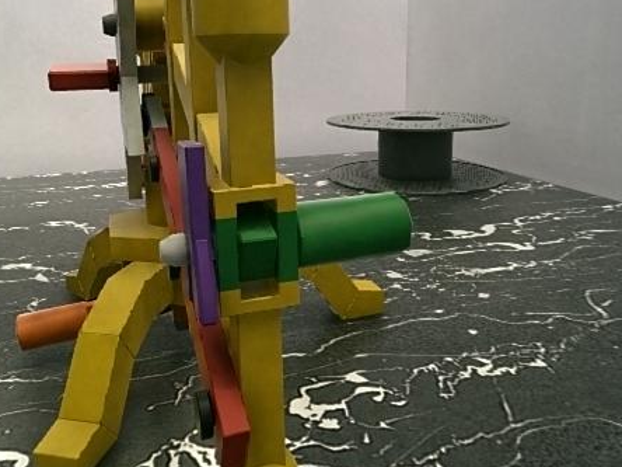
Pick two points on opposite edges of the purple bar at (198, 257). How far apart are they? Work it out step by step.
Real size ≈ 3.8 cm
Edges: (188, 140), (204, 326)
Size in pixels = sqrt((204 - 188)^2 + (326 - 140)^2) = 187 px
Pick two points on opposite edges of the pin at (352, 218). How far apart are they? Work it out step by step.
Real size ≈ 1.5 cm
Edges: (350, 196), (357, 259)
Size in pixels = sqrt((357 - 350)^2 + (259 - 196)^2) = 63 px
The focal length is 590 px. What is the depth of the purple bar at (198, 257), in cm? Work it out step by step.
Depth = focal length * real size / size in pixels = 590 * 3.8 / 187 = 12.0 cm
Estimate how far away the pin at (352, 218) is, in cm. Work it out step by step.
Depth = focal length * real size / size in pixels = 590 * 1.5 / 63 = 14.0 cm
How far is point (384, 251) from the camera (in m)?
0.137
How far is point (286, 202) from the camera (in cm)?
12.6
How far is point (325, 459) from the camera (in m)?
0.200
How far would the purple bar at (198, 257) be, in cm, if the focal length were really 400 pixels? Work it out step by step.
Depth = focal length * real size / size in pixels = 400 * 3.8 / 187 = 8.1 cm
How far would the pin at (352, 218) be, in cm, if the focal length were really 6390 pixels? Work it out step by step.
Depth = focal length * real size / size in pixels = 6390 * 1.5 / 63 = 152.1 cm
